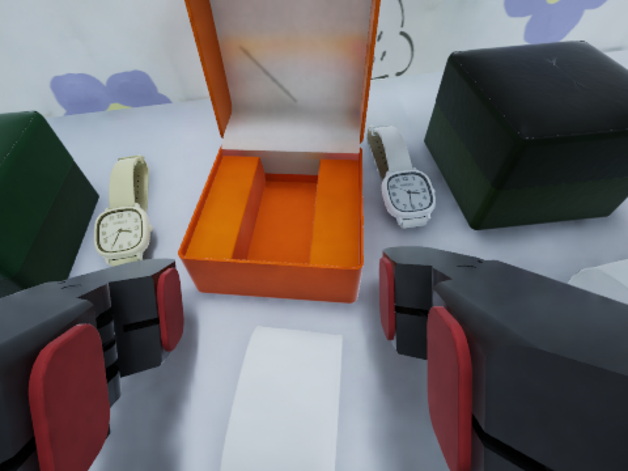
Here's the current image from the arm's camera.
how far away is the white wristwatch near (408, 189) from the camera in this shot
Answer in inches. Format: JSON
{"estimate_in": 9.3}
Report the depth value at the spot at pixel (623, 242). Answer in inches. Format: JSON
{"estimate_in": 9.1}
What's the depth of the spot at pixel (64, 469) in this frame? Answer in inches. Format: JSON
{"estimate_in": 2.7}
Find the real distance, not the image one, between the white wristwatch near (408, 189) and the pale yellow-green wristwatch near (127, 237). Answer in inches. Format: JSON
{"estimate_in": 7.5}
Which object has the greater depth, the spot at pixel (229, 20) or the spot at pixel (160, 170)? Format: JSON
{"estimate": "spot at pixel (160, 170)"}
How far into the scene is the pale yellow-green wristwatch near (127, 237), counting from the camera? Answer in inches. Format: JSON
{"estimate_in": 8.5}
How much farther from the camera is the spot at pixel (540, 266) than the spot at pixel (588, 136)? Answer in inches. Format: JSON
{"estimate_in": 1.4}
